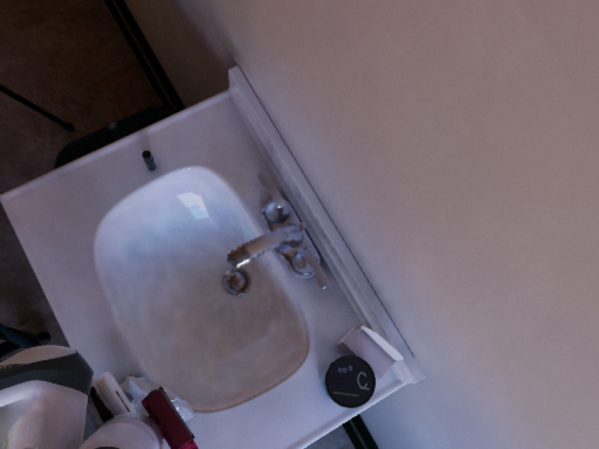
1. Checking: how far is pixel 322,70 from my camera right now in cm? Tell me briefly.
Around 73.5 cm.
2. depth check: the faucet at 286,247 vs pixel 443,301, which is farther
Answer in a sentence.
The faucet at 286,247 is the more distant one.
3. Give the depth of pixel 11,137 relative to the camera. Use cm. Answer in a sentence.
It's roughly 186.7 cm from the lens.
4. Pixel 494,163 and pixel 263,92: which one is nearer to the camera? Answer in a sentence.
Pixel 494,163 is closest.
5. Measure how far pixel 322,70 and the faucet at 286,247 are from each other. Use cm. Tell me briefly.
Approximately 38.3 cm.
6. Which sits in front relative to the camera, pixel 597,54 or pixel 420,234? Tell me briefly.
Should be pixel 597,54.
